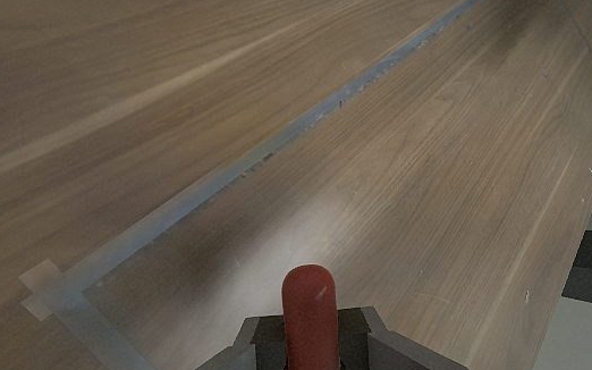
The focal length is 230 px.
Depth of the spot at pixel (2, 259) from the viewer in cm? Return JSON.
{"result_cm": 17.4}
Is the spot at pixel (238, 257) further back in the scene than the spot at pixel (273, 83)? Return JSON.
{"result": false}
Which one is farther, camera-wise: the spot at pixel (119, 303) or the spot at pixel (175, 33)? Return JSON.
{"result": "spot at pixel (175, 33)"}
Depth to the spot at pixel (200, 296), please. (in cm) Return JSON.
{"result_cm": 20.1}
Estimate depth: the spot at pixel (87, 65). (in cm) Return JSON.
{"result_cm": 20.6}
